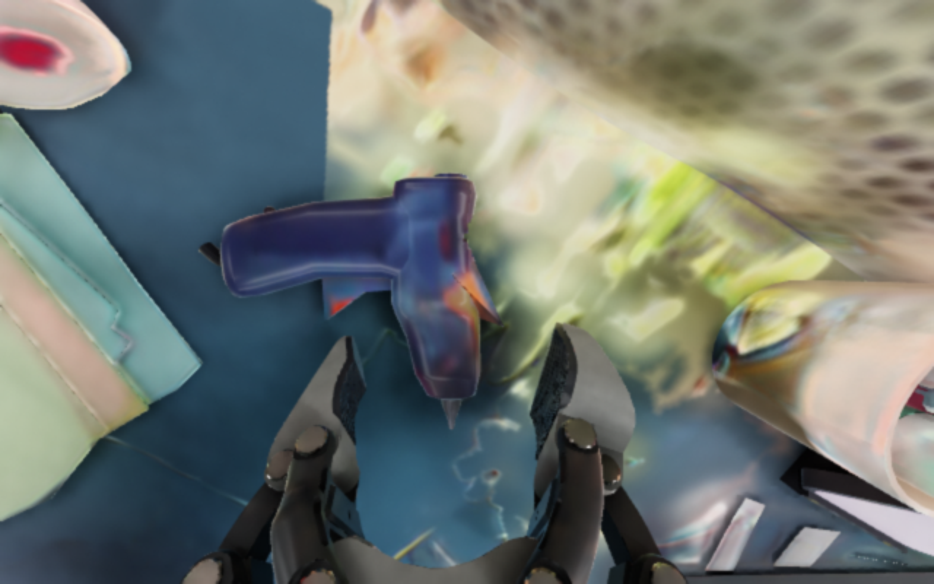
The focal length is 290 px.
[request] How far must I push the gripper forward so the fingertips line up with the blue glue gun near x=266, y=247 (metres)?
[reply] 0.013m
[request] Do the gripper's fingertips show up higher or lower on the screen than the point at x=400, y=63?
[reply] Lower
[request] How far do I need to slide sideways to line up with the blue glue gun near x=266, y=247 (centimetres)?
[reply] Left 7.4cm
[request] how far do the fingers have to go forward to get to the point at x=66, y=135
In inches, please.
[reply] 2.2in
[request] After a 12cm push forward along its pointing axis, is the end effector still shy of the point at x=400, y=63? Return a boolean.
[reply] False
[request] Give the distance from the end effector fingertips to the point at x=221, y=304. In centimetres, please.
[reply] 11.6cm
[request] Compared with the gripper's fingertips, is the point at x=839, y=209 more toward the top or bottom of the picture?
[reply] Top
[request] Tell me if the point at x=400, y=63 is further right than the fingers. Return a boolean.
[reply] False
